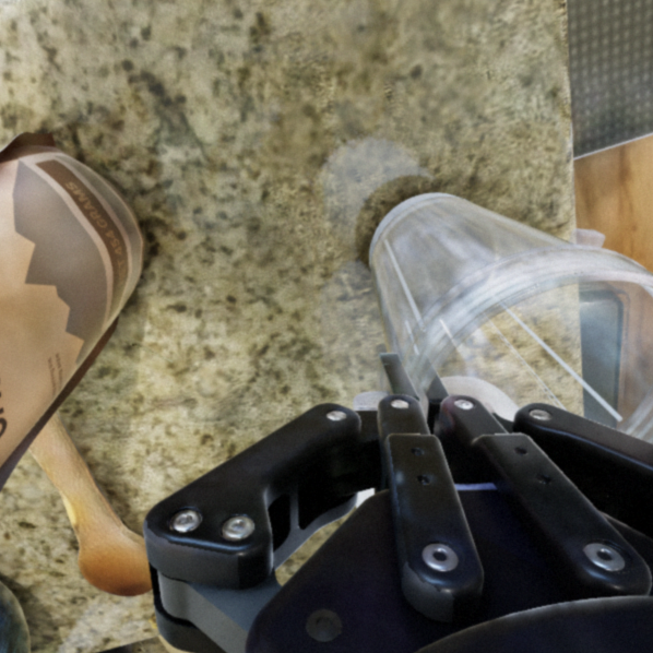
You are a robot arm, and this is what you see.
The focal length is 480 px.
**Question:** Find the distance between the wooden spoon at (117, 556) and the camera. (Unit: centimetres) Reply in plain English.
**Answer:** Estimated at 39.2 cm.

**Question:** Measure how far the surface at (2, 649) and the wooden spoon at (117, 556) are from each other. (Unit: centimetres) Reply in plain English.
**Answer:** About 9.2 cm apart.

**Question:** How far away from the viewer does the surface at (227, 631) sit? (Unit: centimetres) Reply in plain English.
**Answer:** That's 7.8 cm.

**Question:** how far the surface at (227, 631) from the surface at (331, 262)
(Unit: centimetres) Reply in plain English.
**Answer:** Around 24.0 cm.

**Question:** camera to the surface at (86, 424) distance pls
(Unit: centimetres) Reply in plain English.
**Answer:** The surface at (86, 424) sits about 33.7 cm away.

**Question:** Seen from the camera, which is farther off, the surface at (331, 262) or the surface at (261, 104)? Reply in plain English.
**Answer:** Probably the surface at (331, 262).

